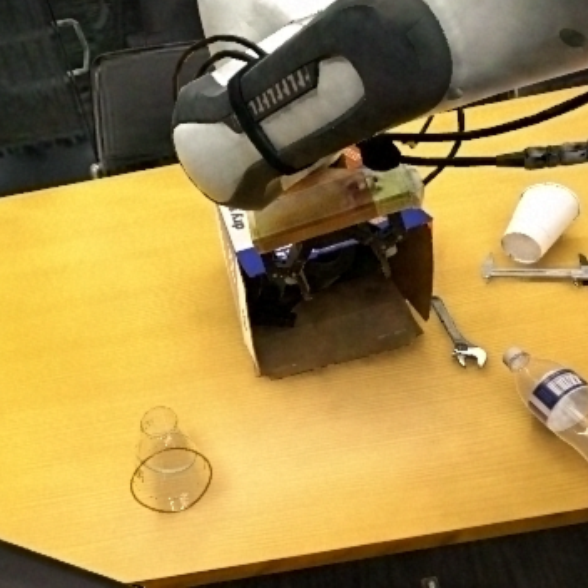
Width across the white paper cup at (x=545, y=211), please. 7.6 cm
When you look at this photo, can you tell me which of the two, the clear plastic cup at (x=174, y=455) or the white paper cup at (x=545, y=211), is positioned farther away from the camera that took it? the white paper cup
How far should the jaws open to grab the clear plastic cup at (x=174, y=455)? 8.8 cm
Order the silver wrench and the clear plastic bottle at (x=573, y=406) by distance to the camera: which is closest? the clear plastic bottle
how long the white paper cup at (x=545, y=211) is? 13.1 cm
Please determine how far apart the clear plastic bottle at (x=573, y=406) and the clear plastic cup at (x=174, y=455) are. 45.6 cm
